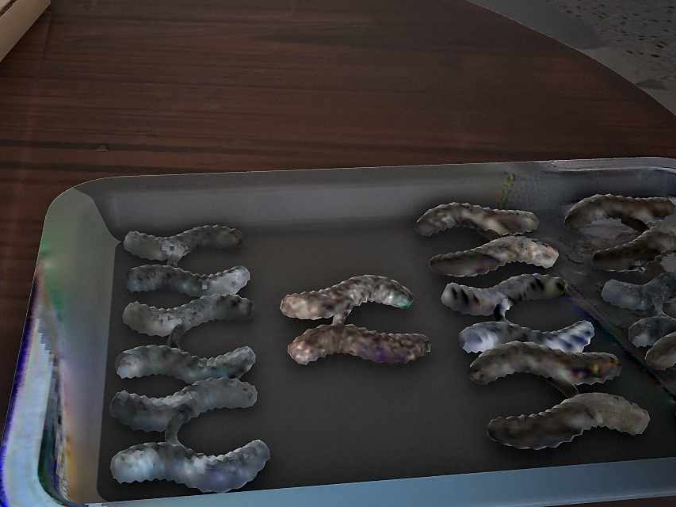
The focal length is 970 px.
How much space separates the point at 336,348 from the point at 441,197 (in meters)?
0.118

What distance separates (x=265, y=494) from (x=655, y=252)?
20.7 cm

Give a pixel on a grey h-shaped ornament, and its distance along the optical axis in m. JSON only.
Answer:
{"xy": [144, 319], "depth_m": 0.361}

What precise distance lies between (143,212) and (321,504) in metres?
0.187

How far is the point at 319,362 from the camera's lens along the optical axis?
35.4 cm

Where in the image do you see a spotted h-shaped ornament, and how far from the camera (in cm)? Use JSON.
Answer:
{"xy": [490, 338], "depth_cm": 36.0}

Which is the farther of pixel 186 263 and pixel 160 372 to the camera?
pixel 186 263

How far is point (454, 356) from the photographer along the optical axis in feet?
1.181

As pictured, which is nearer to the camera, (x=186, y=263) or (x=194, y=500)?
(x=194, y=500)

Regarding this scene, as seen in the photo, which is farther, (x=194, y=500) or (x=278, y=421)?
(x=278, y=421)

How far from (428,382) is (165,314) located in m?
0.101

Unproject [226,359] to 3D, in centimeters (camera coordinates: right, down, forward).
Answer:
(-3.9, 3.7, 34.3)

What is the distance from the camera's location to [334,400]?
1.107 ft

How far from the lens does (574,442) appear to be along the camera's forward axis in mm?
325

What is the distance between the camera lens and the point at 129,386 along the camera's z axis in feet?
1.112

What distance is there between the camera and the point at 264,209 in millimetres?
428

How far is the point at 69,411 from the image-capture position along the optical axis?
1.034ft

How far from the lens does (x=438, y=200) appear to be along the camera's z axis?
1.441 ft

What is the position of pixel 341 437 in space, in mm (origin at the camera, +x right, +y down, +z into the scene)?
(1, 61, 322)
